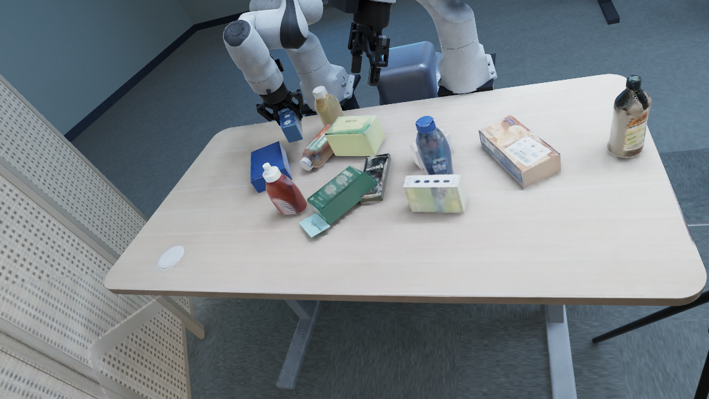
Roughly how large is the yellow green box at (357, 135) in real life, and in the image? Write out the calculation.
Real size: about 17.0 cm
Edges: (325, 135), (384, 135)
Size in the image = 384 - 325 = 59 px
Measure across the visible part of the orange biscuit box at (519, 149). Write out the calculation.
Real size: about 10.5 cm
Edges: (503, 166), (535, 134)
Size in the image = sqrt((535 - 503)^2 + (166 - 134)^2) = 45 px
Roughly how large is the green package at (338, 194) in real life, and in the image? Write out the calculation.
Real size: about 20.5 cm
Edges: (301, 226), (364, 173)
Size in the image = sqrt((364 - 301)^2 + (226 - 173)^2) = 82 px
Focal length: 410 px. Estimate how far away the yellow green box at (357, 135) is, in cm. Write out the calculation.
Depth = focal length * real size / size in the image = 410 * 17.0 / 59 = 118.1 cm
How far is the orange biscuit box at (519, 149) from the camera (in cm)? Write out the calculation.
Depth = focal length * real size / size in the image = 410 * 10.5 / 45 = 95.7 cm
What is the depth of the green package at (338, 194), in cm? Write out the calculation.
Depth = focal length * real size / size in the image = 410 * 20.5 / 82 = 102.5 cm
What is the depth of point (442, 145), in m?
0.95
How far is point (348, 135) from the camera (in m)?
1.14
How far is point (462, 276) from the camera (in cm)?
80.9
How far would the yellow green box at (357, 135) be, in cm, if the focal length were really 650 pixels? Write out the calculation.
Depth = focal length * real size / size in the image = 650 * 17.0 / 59 = 187.3 cm
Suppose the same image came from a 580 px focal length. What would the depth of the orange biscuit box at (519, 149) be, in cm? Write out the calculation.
Depth = focal length * real size / size in the image = 580 * 10.5 / 45 = 135.3 cm
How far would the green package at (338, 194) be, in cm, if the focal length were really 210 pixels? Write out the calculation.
Depth = focal length * real size / size in the image = 210 * 20.5 / 82 = 52.5 cm
